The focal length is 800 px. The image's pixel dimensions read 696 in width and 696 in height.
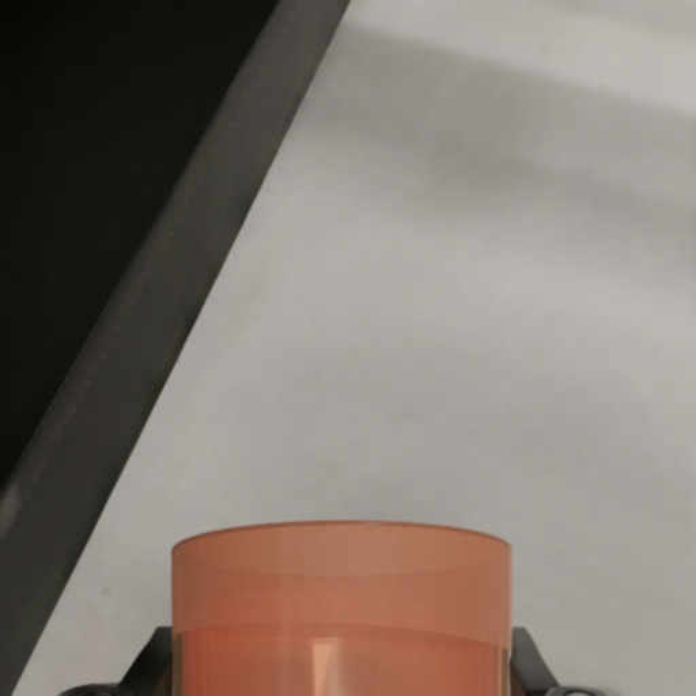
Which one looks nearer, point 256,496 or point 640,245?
point 256,496

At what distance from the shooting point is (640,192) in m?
0.335

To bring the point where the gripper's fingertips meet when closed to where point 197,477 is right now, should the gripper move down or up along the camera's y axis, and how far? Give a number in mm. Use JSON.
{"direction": "up", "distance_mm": 26}

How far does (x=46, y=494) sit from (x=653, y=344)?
220mm

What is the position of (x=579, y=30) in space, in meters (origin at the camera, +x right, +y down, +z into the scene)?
(0.110, -0.150, 0.380)

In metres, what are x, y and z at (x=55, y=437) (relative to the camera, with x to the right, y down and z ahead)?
(-0.082, 0.025, 0.223)

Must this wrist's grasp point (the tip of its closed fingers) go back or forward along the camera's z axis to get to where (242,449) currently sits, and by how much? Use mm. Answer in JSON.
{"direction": "forward", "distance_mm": 106}

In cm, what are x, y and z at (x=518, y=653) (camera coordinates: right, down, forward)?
(3.5, 6.2, 16.2)

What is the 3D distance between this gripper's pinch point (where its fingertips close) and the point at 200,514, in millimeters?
109

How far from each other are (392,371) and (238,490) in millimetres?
72

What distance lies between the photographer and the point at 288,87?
0.347 meters

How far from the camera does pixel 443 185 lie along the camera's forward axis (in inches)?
13.48

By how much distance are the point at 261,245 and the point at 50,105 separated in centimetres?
9.9

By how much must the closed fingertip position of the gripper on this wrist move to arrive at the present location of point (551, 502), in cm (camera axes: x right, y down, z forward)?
(7.2, -2.0, 9.1)

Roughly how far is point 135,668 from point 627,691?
16.6 centimetres

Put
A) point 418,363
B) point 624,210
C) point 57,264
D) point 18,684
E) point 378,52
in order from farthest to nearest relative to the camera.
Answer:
point 378,52 → point 624,210 → point 418,363 → point 18,684 → point 57,264

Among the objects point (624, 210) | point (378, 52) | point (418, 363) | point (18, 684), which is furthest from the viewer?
point (378, 52)

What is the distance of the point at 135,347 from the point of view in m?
0.273

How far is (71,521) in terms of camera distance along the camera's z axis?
264mm

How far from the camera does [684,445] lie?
0.285 m

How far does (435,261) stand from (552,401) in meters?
0.074

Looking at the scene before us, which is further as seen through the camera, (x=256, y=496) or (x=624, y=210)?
(x=624, y=210)

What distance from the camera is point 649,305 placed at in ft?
1.020

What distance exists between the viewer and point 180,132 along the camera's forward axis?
259 millimetres

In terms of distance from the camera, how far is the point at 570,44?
0.376 meters

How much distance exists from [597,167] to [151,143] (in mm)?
190

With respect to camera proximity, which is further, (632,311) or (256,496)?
(632,311)
